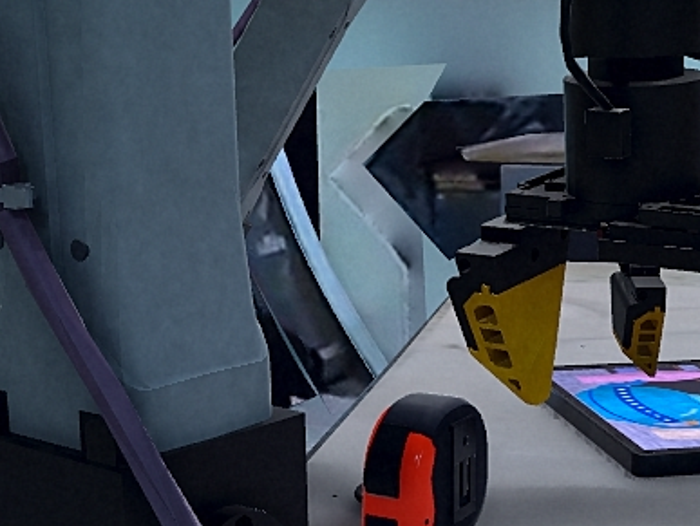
quick q: point <272, 496> under 20 centimeters from the cam? no
Point <145, 474> — depth (cm)? 33.2
What is the depth value of point <375, 411> (cm)? 103.0
How much greater is the camera distance to point <579, 508> than to point <489, 232> (cm)? 18.6
Tell me: point <295, 508> or point <554, 405>, which is nearer the camera? point <295, 508>
